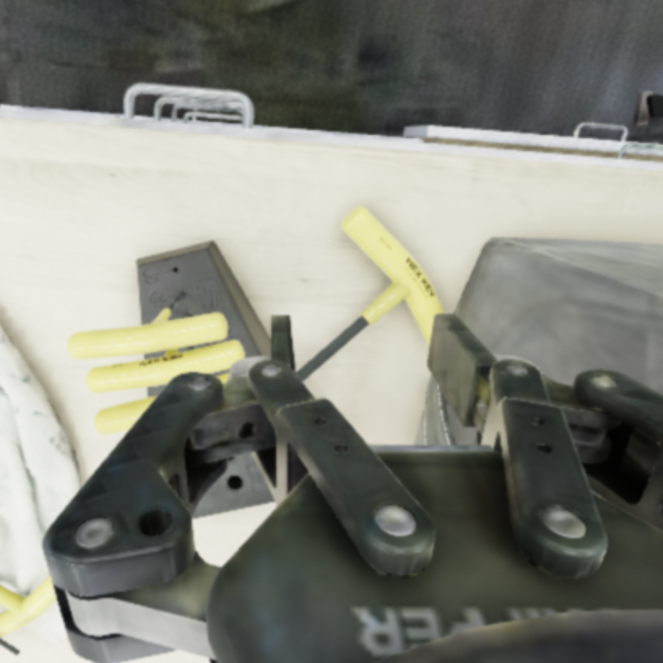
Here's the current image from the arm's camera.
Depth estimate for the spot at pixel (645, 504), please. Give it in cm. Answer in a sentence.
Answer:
Relative to the camera, the spot at pixel (645, 504) sits at a depth of 11.8cm.
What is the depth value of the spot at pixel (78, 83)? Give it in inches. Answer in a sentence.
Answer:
The distance between the lens and the spot at pixel (78, 83) is 38.5in.
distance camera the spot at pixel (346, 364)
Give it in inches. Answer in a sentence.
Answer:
The spot at pixel (346, 364) appears at a camera distance of 14.5in.
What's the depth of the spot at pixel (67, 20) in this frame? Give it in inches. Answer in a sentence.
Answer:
From the lens, the spot at pixel (67, 20) is about 36.6in away.
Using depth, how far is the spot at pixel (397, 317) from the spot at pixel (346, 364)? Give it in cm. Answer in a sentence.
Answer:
The estimated distance from the spot at pixel (346, 364) to the spot at pixel (397, 317) is 5.2cm.
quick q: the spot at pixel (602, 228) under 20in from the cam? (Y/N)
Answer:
Y.
